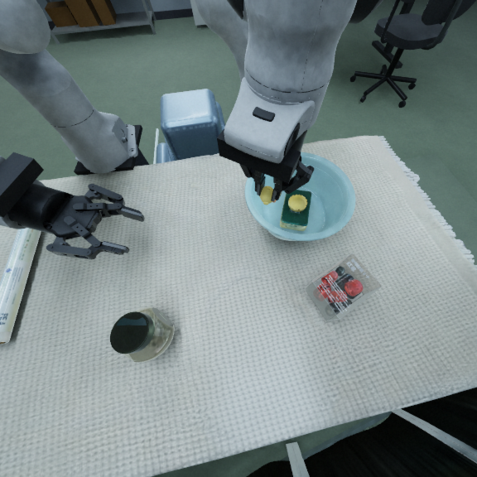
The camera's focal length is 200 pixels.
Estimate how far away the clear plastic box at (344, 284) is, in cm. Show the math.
Real size ≈ 12.8 cm
Endpoints: (317, 306), (366, 268)
Apparent size = √((366 − 317)² + (306 − 268)²) = 62 px
Distance = focal length × real size ÷ apparent size = 200 × 12.8 ÷ 62 = 41.3 cm
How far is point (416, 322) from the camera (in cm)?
43.3
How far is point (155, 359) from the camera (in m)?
0.40
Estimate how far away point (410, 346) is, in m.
0.41
